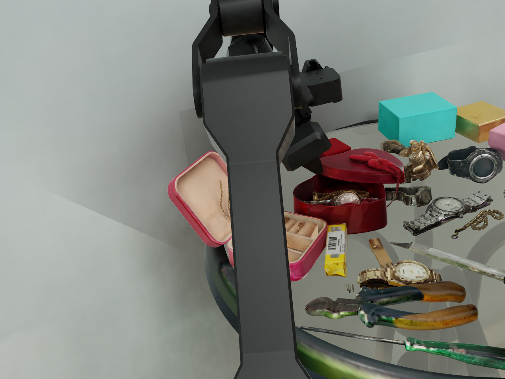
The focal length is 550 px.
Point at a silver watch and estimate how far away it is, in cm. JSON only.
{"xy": [436, 215], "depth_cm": 76.0}
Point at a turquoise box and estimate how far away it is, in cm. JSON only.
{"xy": [438, 119], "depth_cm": 96.7}
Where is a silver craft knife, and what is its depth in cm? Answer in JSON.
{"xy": [476, 269], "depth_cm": 66.4}
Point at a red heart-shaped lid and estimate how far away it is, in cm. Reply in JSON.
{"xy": [341, 164], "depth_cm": 82.6}
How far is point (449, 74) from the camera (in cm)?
113.9
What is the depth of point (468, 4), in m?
1.087
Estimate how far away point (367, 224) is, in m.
0.760
